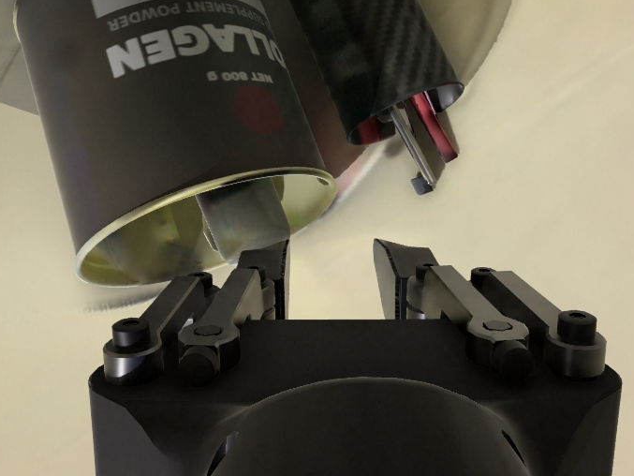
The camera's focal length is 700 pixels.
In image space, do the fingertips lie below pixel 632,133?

Yes.

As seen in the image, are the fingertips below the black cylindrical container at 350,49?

Yes.

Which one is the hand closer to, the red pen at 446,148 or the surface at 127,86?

The surface at 127,86 is the nearer one.

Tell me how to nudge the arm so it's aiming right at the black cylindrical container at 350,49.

Approximately 1 cm to the right and 6 cm up.

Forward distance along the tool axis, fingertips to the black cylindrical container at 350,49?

Close to 14 cm.

